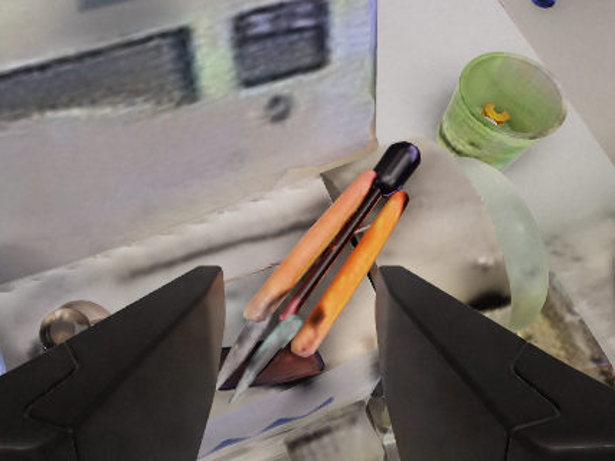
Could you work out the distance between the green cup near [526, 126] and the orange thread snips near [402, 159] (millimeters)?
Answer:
294 mm or so.
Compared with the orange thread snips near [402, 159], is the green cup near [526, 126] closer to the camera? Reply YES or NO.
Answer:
NO.
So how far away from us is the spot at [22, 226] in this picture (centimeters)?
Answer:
About 15.9 cm.
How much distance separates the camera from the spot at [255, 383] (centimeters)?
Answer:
Somewhere near 17.5 cm.
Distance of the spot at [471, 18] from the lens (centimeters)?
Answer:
About 51.3 cm.
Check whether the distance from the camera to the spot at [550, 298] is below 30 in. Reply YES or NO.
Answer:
YES.
